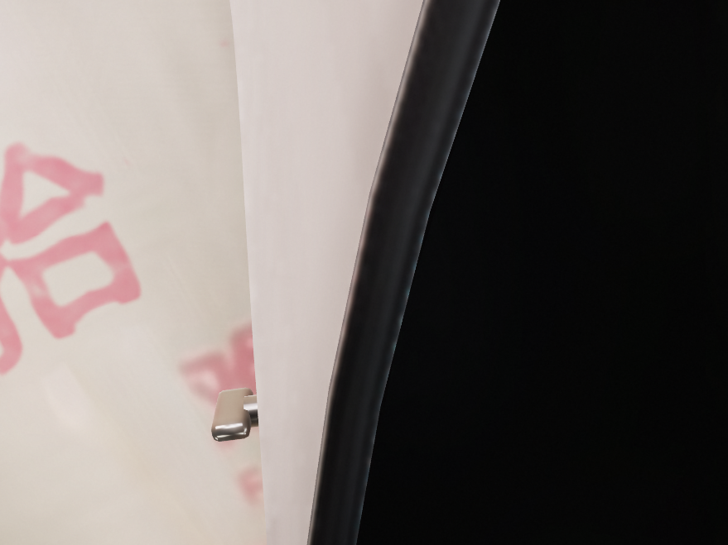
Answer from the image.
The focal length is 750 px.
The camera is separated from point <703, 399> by 7.7 inches.
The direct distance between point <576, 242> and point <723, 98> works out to 1.6 inches.
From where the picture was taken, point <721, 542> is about 7.5 inches away.
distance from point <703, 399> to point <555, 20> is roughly 4.0 inches
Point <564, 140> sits 6.7 inches from the camera.
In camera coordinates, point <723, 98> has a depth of 6.3 inches.
